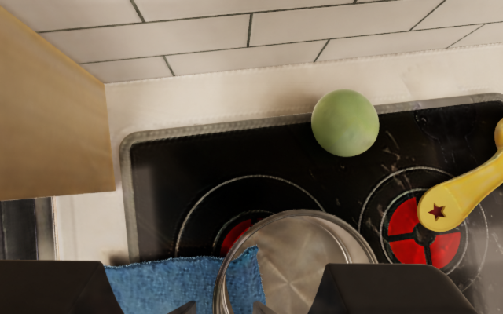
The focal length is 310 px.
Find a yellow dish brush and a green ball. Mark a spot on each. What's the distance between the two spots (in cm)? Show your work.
Yellow dish brush: at (466, 198), depth ≈ 20.8 cm
Green ball: at (332, 118), depth ≈ 17.7 cm
Offset in the image plane ≈ 11.0 cm
Depth offset = 20.8 − 17.7 = 3.1 cm
Total distance = √(offset in the image plane² + depth offset²) = √(11.0² + 3.1²) = 11.4 cm
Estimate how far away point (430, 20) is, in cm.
17.7
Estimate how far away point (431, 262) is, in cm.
21.1
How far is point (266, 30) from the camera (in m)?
0.164
